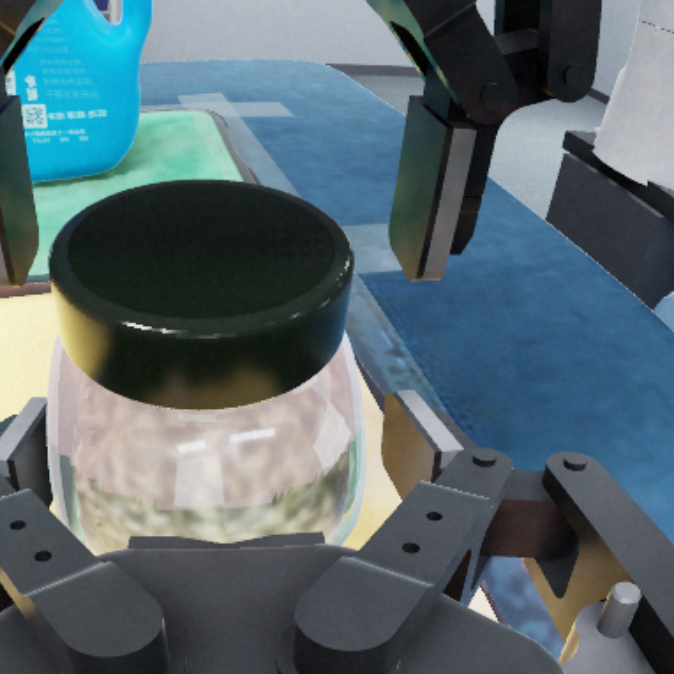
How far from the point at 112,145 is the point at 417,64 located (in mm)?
296

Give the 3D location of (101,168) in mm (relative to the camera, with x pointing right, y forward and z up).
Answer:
(-159, 354, 114)

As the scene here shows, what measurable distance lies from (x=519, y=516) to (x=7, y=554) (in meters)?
0.090

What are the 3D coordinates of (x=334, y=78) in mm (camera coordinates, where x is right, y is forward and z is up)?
(3, 667, 321)

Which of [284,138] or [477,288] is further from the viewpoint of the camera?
[284,138]

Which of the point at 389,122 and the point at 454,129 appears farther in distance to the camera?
the point at 389,122

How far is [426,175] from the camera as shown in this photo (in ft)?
0.378

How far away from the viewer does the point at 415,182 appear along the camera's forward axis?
0.397ft

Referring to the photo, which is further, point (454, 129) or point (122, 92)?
point (122, 92)

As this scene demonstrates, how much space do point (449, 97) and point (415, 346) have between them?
0.170 m

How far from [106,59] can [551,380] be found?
315 millimetres

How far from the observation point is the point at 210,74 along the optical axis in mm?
632

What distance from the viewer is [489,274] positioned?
0.326 meters

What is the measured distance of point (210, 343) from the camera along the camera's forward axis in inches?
3.63

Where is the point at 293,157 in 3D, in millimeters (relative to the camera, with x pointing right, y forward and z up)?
(-32, 433, 140)

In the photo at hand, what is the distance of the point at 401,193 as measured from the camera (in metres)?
0.130

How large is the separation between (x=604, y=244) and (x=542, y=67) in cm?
47.5

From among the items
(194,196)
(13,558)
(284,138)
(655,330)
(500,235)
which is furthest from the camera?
(284,138)

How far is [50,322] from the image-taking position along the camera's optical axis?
0.238m

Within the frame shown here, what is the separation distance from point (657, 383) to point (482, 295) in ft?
0.350

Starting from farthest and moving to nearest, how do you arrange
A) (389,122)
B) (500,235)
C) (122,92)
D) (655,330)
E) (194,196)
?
(389,122)
(500,235)
(122,92)
(655,330)
(194,196)

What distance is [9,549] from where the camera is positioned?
0.066 metres

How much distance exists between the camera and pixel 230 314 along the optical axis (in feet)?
0.314
